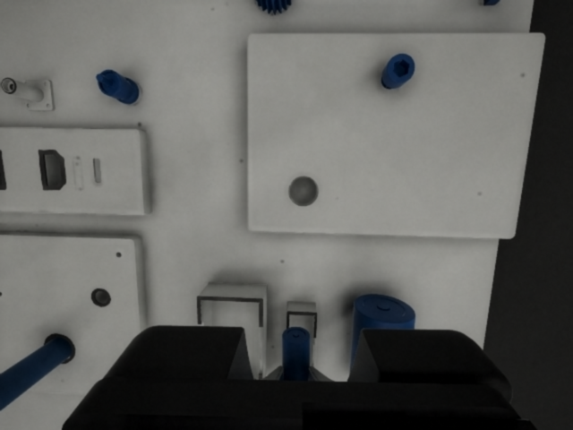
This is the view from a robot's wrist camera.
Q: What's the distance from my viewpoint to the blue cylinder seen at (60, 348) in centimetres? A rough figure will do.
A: 16 cm
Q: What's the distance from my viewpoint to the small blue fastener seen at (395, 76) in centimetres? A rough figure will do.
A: 12 cm
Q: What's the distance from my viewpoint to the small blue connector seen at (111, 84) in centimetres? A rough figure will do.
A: 14 cm
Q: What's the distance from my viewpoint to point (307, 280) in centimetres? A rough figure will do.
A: 16 cm
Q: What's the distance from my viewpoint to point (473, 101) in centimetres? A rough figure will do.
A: 13 cm
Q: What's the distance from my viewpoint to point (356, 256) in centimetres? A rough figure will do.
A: 16 cm
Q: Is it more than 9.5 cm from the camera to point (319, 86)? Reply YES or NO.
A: YES
